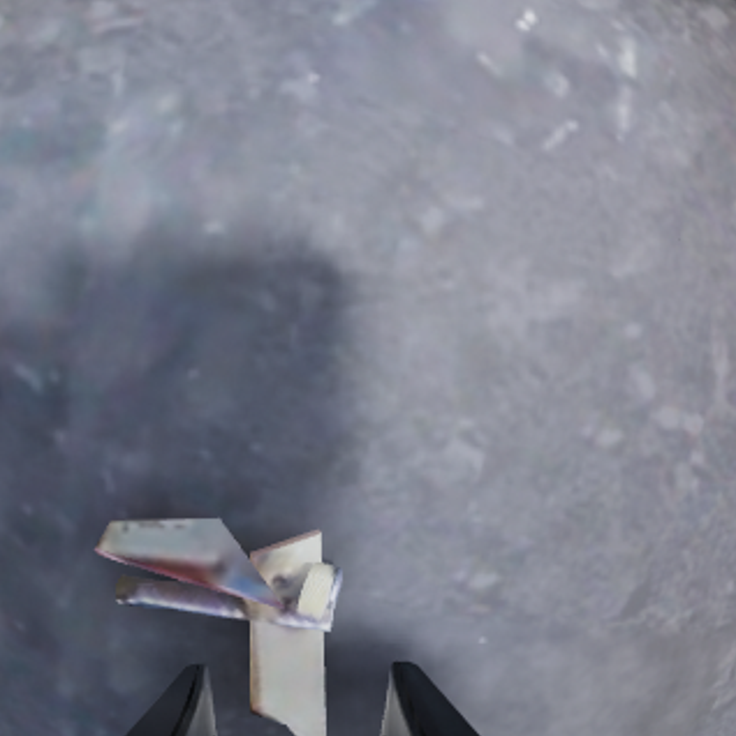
Camera distance of the cream angled plate located at (x=285, y=702)?
Answer: About 9.2 cm.
What's the spatial distance between the spot at (x=144, y=540) and the cream angled plate located at (x=285, y=702)?
Answer: Around 3.8 cm.
Find the distance between the spot at (x=151, y=526) and the spot at (x=163, y=538).
Answer: It's about 0.3 cm.
Give the 3D distance separating the spot at (x=269, y=570) and the spot at (x=174, y=732).
Answer: Estimated: 3.0 cm.
How far off is the spot at (x=170, y=582) from the spot at (x=156, y=591)?
Answer: Close to 0.3 cm.
From where this photo was taken, how far away is the spot at (x=163, y=538)?
Answer: Around 8.5 cm.
